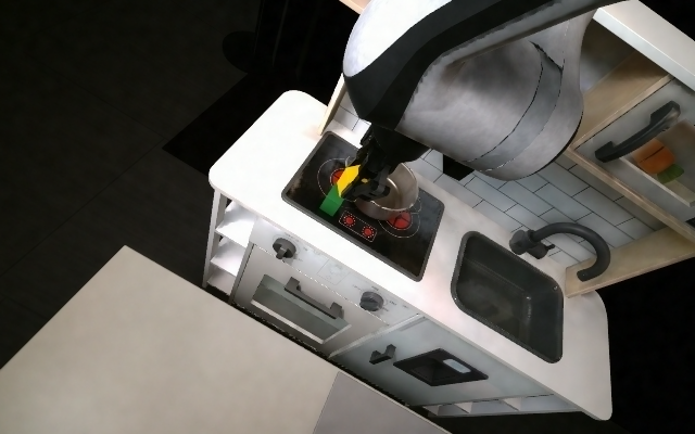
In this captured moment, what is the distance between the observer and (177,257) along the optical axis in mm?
1022

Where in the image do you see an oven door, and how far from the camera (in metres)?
[287,311], 0.893 metres

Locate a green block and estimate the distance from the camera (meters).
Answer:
(331,198), 0.573 meters

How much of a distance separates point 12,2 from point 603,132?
1768 mm

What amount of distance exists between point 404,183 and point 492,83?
1.470 ft

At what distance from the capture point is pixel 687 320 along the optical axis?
150.9 cm

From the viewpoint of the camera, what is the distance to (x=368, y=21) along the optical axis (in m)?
0.222

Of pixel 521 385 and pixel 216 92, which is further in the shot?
pixel 216 92

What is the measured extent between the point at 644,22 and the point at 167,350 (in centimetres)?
73.7

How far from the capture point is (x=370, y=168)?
45.6 centimetres

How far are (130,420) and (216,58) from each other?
1.356m

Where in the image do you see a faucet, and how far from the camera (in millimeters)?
(533, 249), 706 millimeters

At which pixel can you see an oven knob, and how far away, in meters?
[366, 303], 0.628 meters

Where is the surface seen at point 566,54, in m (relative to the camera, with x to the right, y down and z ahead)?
(0.150, -0.112, 0.247)

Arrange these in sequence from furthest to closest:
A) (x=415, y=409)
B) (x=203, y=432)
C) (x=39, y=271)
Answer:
(x=415, y=409) → (x=39, y=271) → (x=203, y=432)

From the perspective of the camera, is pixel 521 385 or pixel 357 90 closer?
pixel 357 90

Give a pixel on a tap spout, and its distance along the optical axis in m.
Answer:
(590, 238), 0.622 m

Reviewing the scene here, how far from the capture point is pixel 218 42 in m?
1.498

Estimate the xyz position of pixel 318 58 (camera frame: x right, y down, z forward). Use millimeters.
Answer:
(-115, -636, 1436)

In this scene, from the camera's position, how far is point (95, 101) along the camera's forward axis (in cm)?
116.0

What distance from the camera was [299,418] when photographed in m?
0.556

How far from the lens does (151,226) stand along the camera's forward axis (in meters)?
1.037
